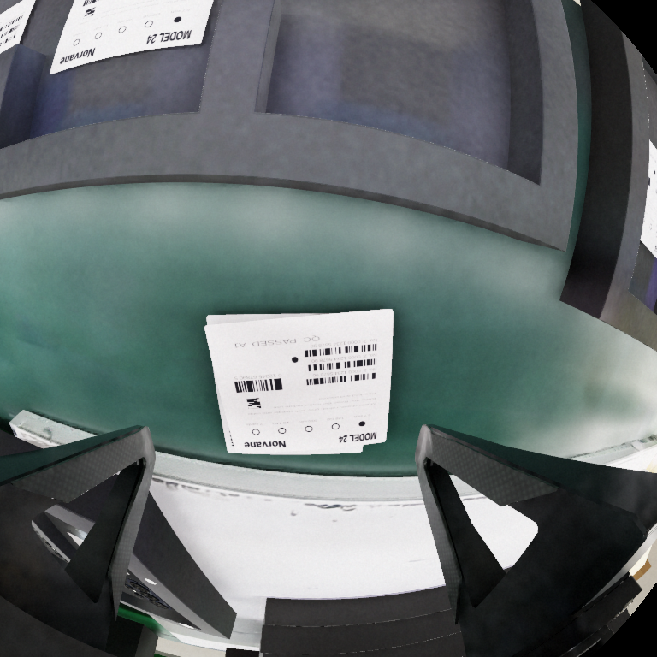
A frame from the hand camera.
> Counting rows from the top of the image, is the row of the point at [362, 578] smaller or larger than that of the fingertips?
larger
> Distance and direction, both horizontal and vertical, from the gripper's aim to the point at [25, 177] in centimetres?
left: 9.9 centimetres / up: 9.8 centimetres
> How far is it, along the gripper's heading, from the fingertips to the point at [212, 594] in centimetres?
2.8 centimetres
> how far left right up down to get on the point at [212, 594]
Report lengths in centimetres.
left: 5.8 centimetres / down: 17.4 centimetres
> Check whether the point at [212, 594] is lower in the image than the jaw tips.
yes
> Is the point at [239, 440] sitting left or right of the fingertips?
left
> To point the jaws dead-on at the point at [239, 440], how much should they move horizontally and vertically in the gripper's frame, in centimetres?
left: 2.4 centimetres / down: 3.0 centimetres
